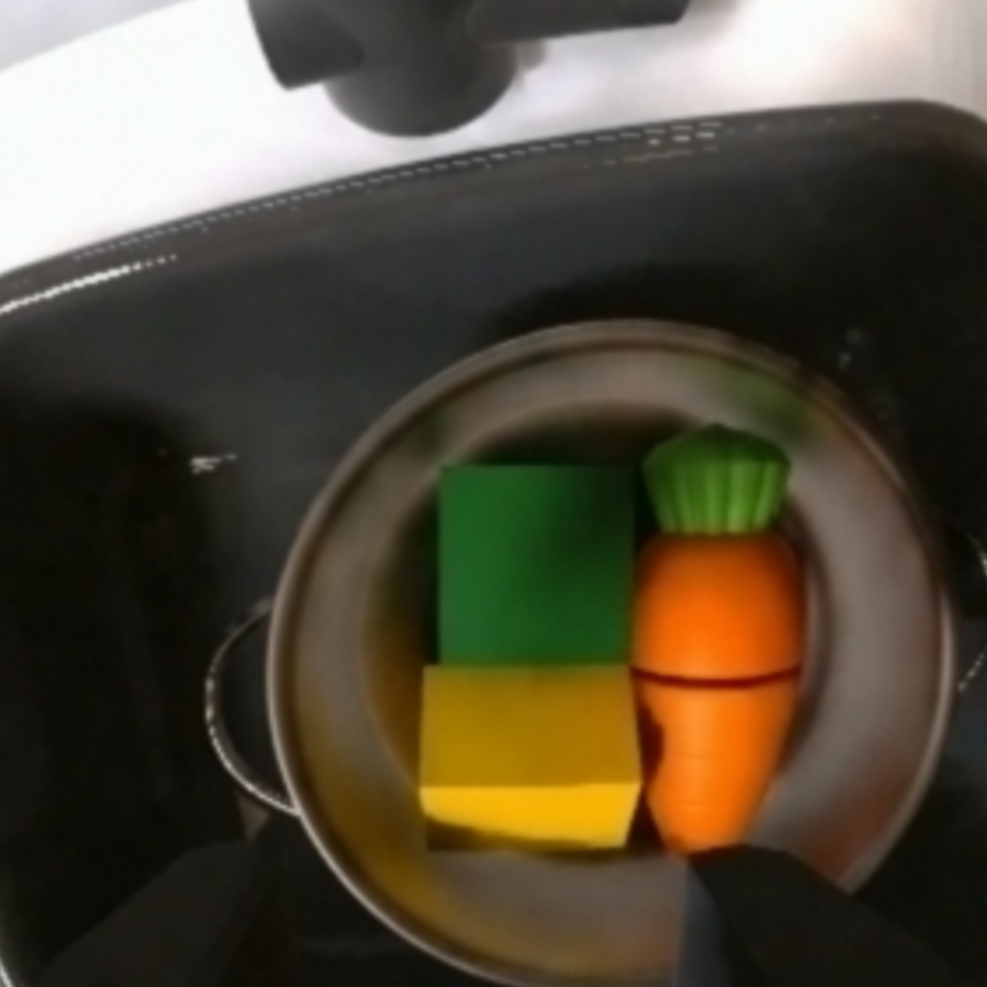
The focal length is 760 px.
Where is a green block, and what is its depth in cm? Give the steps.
Location: (540, 523)
Endpoints: (537, 465), (537, 665)
Size in pixels = 665 - 465 = 200 px
Physical size ≈ 3.8 cm
Distance from the camera = focal length * physical size / size in pixels = 760 * 3.8 / 200 = 14.4 cm
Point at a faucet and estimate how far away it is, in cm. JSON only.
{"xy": [404, 47], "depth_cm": 9.7}
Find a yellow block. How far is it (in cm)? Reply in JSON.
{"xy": [568, 789], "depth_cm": 12.2}
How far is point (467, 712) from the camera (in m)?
0.132
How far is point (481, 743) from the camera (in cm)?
12.7
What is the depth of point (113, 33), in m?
0.133
